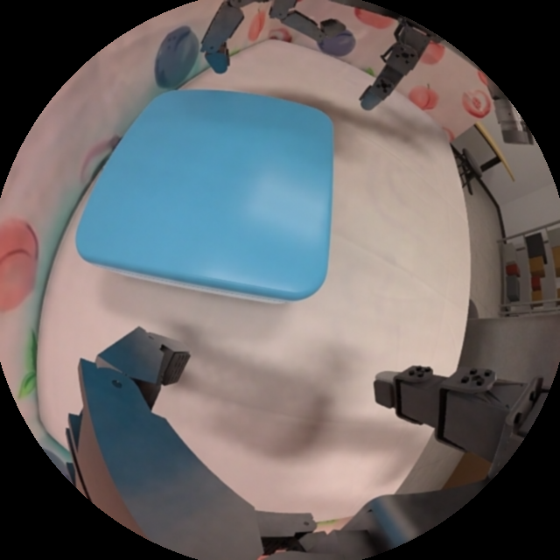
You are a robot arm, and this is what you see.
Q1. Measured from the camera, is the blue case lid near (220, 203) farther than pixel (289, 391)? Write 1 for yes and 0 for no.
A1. 0

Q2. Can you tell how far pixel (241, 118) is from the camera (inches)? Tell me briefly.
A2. In camera coordinates, pixel (241, 118) has a depth of 4.9 in.

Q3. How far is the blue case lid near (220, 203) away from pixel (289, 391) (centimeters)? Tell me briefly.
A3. Pixel (289, 391) lies at a distance from the blue case lid near (220, 203) of about 17.0 cm.

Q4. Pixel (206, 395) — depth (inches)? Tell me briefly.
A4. The range from the camera to pixel (206, 395) is 6.1 in.

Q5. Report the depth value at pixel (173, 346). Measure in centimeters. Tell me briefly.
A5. Pixel (173, 346) lies at roughly 9.4 cm from the camera.

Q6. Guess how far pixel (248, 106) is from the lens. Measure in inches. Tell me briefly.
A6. In this image, the depth of pixel (248, 106) is roughly 5.1 in.

